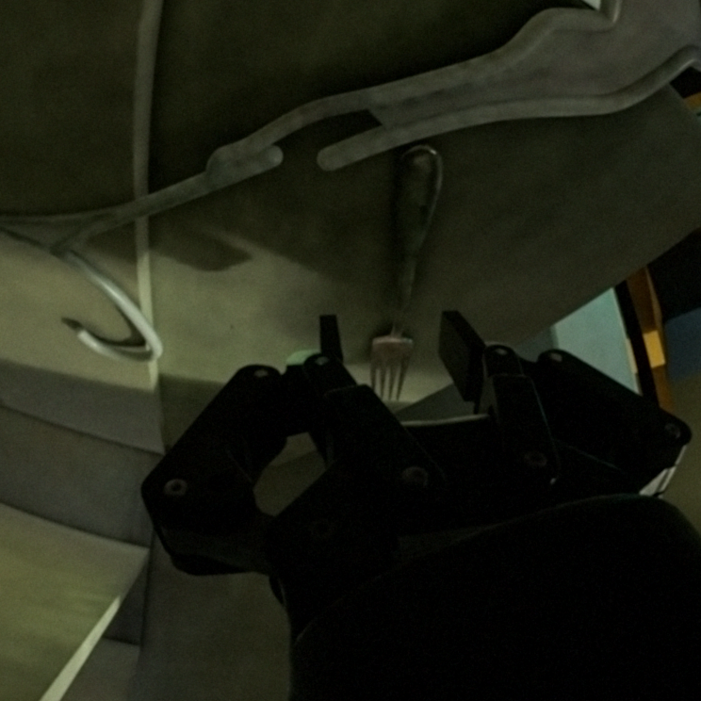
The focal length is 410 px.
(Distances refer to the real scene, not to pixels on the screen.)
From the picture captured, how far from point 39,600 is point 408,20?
31.1 cm

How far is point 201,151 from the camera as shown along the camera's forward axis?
0.380 feet

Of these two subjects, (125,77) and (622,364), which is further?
(622,364)

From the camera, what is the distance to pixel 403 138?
0.296 ft

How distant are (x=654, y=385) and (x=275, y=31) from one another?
84.5cm

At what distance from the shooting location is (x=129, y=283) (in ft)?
0.540

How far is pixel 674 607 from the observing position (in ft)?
0.087

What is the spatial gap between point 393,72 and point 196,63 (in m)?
0.054

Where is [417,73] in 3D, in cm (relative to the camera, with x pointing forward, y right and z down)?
(8.9, 1.9, -7.2)

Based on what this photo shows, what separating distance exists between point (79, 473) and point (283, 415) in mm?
658

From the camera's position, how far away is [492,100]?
0.260 ft

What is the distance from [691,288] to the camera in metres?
0.650

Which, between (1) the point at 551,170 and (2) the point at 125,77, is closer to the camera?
(2) the point at 125,77

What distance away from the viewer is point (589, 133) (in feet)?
0.323

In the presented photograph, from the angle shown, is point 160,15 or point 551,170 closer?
point 160,15

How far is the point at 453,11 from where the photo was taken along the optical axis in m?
0.072

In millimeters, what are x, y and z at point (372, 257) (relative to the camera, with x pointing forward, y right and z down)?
(164, 9, -38)
